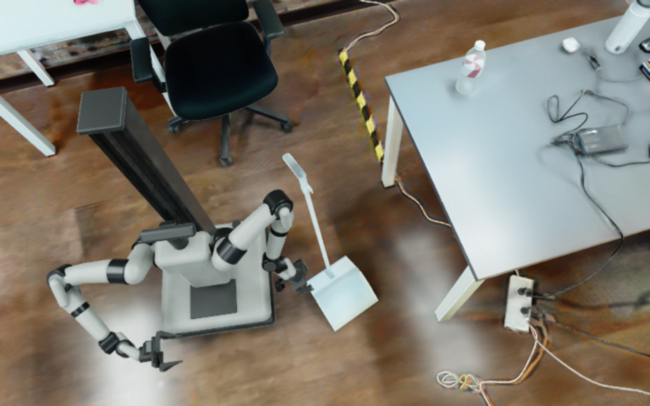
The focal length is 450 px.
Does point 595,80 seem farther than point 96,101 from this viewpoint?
Yes

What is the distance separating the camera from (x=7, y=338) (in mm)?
2099

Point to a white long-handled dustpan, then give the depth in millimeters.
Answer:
(347, 286), 2130 millimeters

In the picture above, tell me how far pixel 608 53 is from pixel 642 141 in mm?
395

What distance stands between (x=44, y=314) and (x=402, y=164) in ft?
6.287

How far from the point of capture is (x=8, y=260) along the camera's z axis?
2.274 meters

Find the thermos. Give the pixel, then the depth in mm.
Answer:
[630,29], 1580 mm

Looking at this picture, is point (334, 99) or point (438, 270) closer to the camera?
point (438, 270)

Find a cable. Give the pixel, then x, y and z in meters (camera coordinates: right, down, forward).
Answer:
[586, 92], at (0.931, -0.392, 1.602)

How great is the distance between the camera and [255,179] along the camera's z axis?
7.933 feet

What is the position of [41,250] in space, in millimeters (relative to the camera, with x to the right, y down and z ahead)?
(-1438, 243, 2290)

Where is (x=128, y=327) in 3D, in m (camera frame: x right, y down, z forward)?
(-0.914, 0.580, 2.095)

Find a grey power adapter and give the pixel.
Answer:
[592, 136]

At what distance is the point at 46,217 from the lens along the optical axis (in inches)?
93.45

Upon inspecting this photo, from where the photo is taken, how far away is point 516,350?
6.469 feet

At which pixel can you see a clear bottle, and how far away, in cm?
(470, 64), 150.2 cm

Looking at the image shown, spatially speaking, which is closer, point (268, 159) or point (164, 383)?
point (164, 383)

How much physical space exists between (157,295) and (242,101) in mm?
1008

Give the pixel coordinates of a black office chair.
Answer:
(235, 70)

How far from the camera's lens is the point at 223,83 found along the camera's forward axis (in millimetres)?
2110

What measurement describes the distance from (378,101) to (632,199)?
1477 millimetres

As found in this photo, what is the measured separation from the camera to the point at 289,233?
2268 millimetres

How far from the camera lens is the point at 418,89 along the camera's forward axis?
165.5 centimetres
